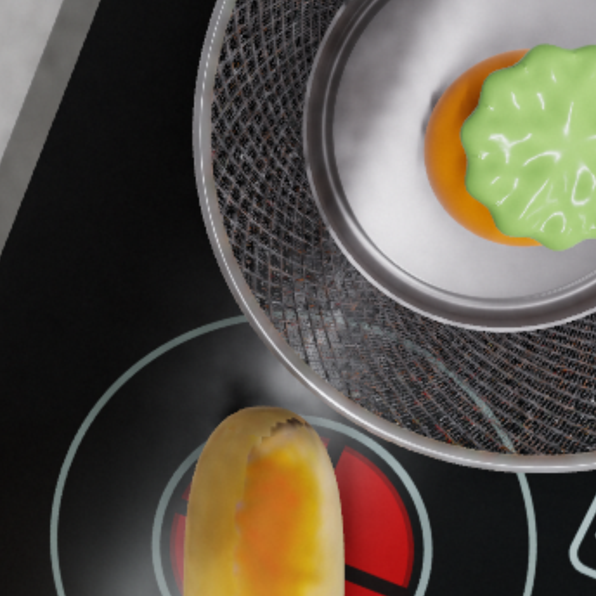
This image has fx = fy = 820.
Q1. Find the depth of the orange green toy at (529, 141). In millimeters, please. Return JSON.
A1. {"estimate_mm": 134}

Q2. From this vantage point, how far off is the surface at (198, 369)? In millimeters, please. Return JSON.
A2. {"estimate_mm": 198}

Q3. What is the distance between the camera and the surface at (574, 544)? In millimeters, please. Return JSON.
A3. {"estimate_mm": 201}

